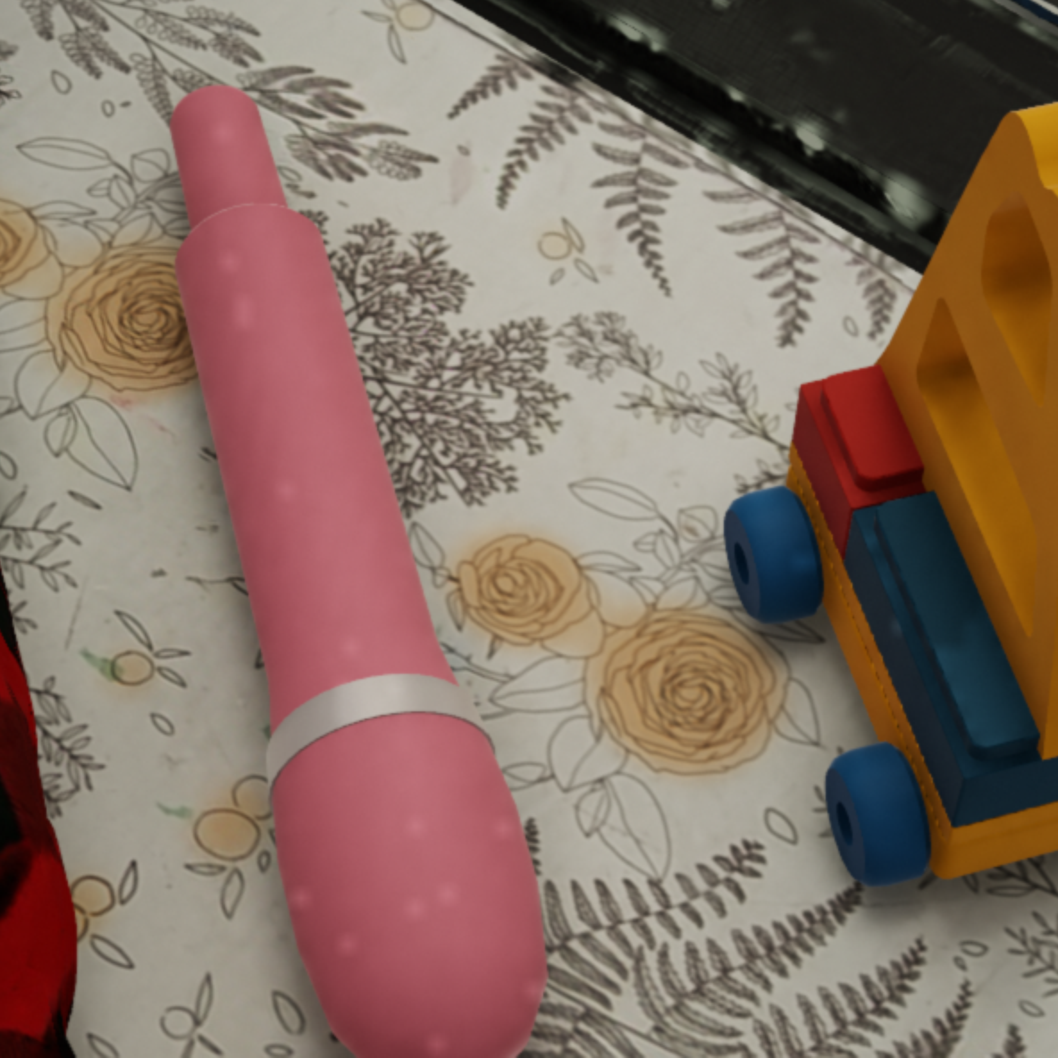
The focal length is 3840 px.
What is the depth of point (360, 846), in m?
0.72
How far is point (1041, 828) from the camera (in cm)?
75.5
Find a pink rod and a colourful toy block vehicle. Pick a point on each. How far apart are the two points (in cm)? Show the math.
Pink rod: at (426, 778), depth ≈ 72.4 cm
Colourful toy block vehicle: at (965, 501), depth ≈ 74.0 cm
Gap in the image plane ≈ 11.5 cm
Depth gap = 74.0 - 72.4 = 1.6 cm
Straight-line distance = √(gap in the image plane² + depth gap²) = √(11.5² + 1.6²) = 11.6 cm
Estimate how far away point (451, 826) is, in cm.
71.8
